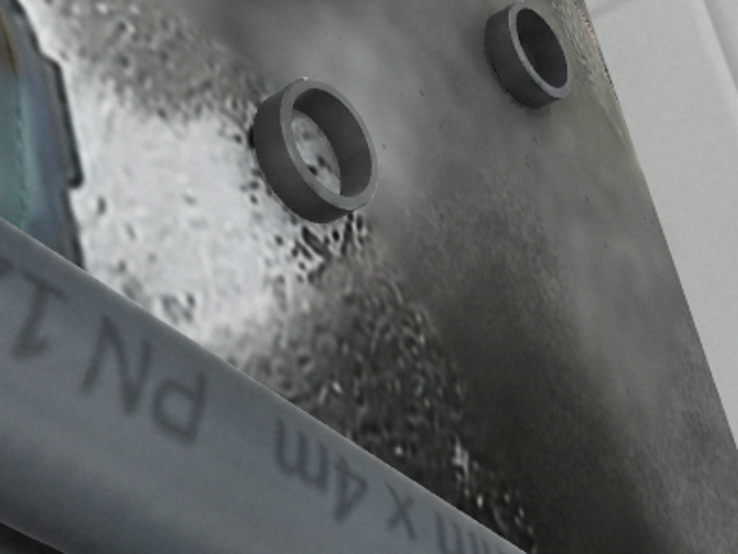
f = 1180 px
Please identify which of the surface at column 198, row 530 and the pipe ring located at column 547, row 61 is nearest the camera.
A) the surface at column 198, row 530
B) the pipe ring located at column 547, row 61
A)
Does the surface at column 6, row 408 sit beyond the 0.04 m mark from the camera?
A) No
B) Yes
B)
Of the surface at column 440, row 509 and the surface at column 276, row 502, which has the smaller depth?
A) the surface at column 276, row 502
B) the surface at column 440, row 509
A)
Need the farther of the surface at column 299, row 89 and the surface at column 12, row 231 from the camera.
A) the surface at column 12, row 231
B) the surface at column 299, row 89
B)
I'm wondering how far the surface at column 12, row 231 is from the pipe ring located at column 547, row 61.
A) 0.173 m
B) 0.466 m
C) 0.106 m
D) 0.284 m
A)
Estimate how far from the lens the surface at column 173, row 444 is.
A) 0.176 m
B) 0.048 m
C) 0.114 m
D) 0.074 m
C)
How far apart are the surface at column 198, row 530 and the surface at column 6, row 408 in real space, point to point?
0.025 m.
